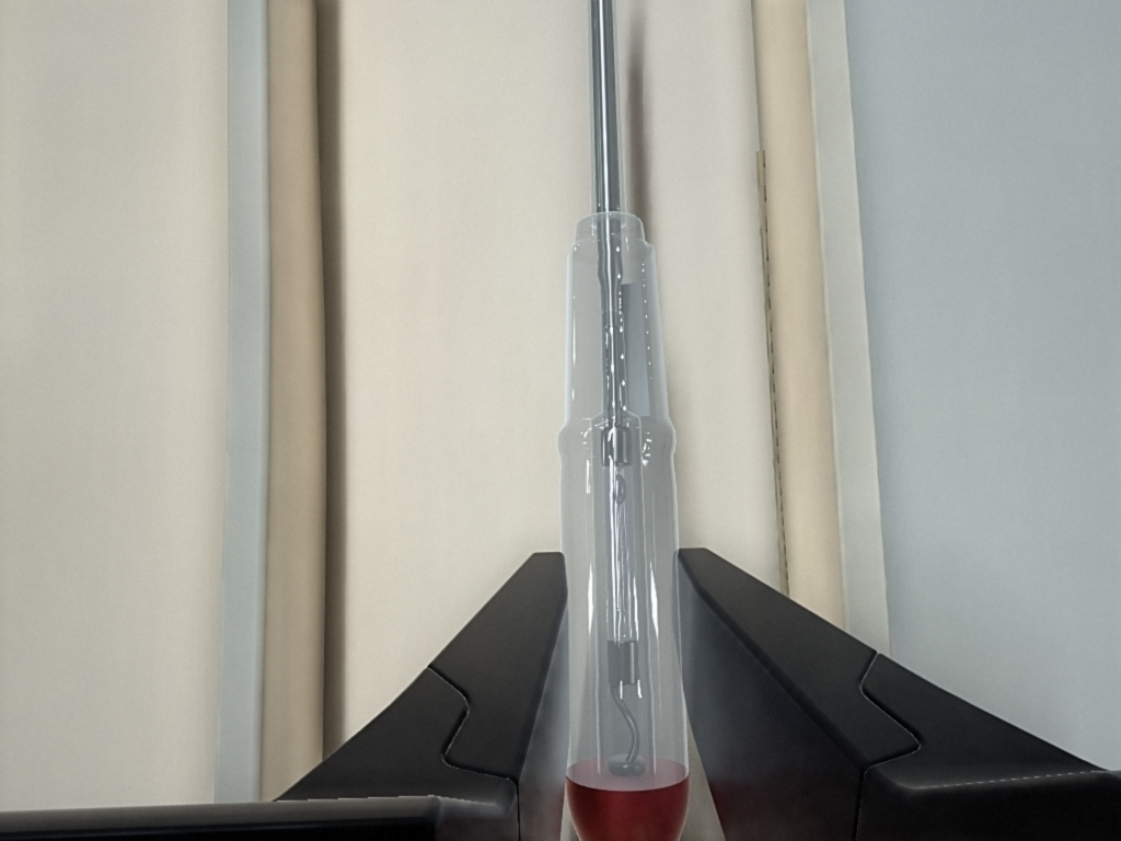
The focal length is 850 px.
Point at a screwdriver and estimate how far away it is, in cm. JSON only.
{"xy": [623, 425], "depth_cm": 10.2}
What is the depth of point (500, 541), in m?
0.141
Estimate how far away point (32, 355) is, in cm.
14.3
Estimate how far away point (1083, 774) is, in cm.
3.8
